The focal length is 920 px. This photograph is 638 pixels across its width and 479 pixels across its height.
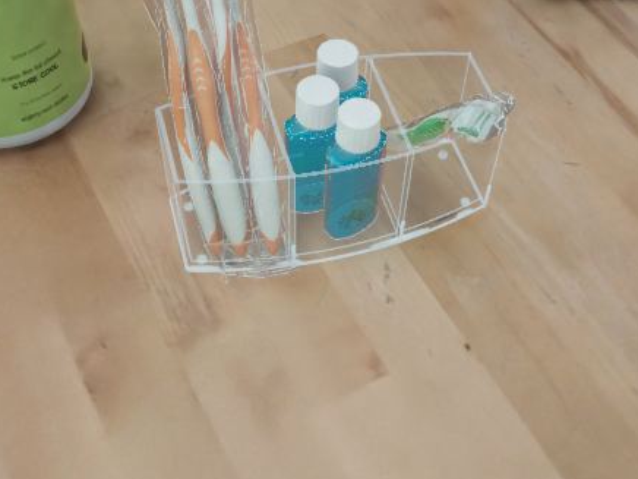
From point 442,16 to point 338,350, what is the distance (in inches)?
11.16

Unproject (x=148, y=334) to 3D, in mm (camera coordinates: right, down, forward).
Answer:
(-90, 50, 496)

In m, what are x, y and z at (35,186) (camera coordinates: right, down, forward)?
(-0.168, -0.031, 0.554)

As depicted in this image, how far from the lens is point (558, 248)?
534 mm

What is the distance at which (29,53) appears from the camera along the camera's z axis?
0.520m

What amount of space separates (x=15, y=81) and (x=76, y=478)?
0.225 metres

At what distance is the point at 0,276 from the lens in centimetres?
51.6

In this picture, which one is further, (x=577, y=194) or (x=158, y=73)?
(x=158, y=73)

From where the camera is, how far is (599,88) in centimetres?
61.4

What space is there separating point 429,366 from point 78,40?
0.285m

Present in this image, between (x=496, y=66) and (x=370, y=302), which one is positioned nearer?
(x=370, y=302)

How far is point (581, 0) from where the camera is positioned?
26.31 inches

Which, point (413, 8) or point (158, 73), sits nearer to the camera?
point (158, 73)

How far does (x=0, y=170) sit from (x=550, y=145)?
34.0cm

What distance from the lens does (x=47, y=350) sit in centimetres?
48.9

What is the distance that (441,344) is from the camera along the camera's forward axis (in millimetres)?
495

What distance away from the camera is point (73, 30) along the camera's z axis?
1.798ft

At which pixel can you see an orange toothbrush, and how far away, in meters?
[176,88], 0.472 meters
